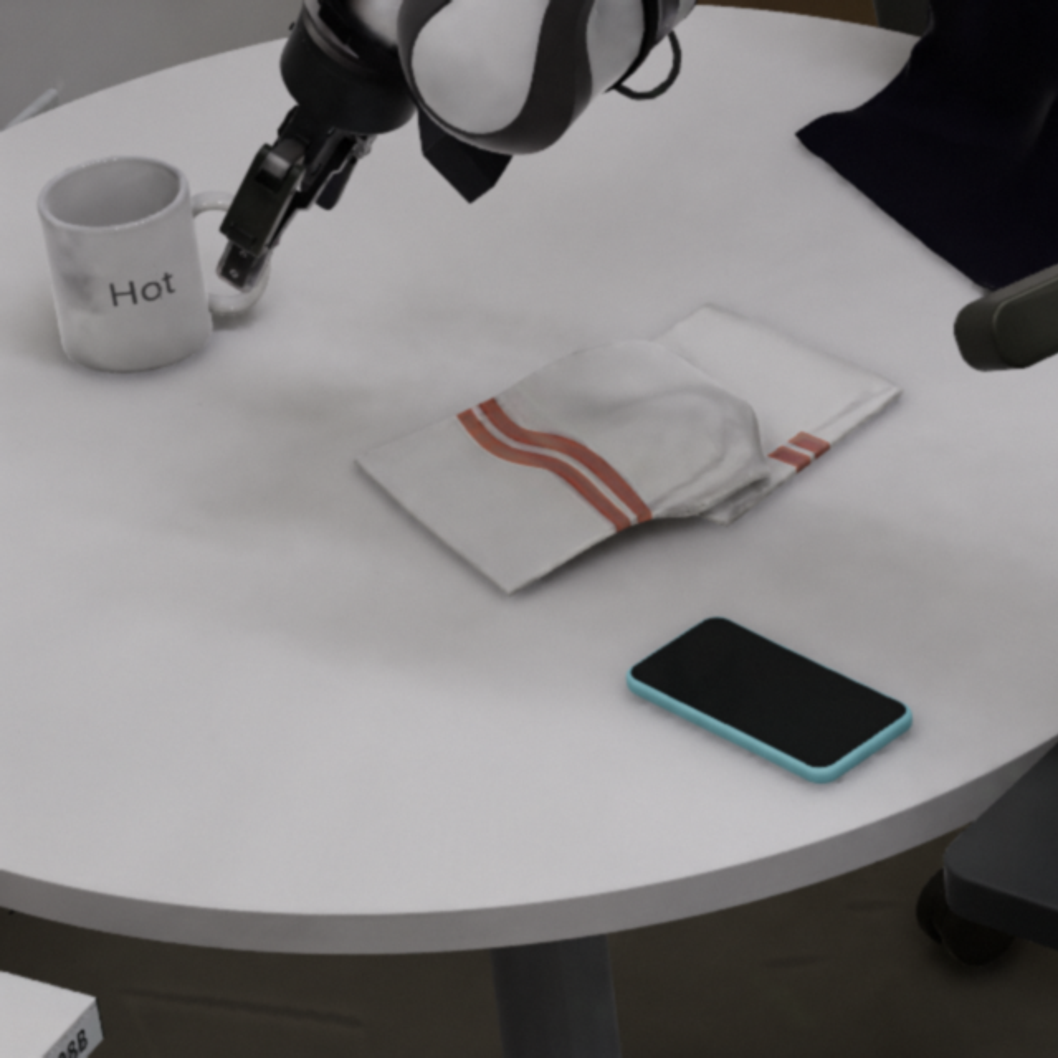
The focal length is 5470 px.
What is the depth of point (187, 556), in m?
2.880
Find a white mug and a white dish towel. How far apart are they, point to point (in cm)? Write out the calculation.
White mug: at (149, 270), depth ~ 300.3 cm
White dish towel: at (710, 384), depth ~ 292.3 cm
Offset in the image plane ~ 31.7 cm
Depth offset = 300.3 - 292.3 = 8.0 cm
Distance = sqrt(offset in the image plane**2 + depth offset**2) = sqrt(31.7**2 + 8.0**2) = 32.7 cm
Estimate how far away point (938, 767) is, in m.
2.678
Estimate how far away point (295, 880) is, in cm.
263.8
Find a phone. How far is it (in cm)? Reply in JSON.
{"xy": [691, 676], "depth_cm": 273.9}
